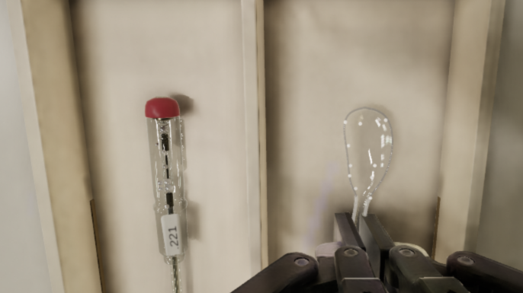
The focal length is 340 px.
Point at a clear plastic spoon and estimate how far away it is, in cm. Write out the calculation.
Pixel: (371, 134)
Edges: (347, 171), (388, 167)
Size in pixels = √((388 - 347)² + (171 - 167)²) = 41 px
Physical size ≈ 1.9 cm
Distance from the camera = focal length · physical size / size in pixels = 340 · 1.9 / 41 = 15.8 cm
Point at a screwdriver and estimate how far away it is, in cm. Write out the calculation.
Pixel: (165, 185)
Edges: (152, 206), (187, 204)
Size in pixels = √((187 - 152)² + (206 - 204)²) = 35 px
Physical size ≈ 1.5 cm
Distance from the camera = focal length · physical size / size in pixels = 340 · 1.5 / 35 = 14.6 cm
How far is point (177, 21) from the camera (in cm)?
15.2
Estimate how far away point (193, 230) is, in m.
0.172
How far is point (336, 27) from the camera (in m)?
0.153
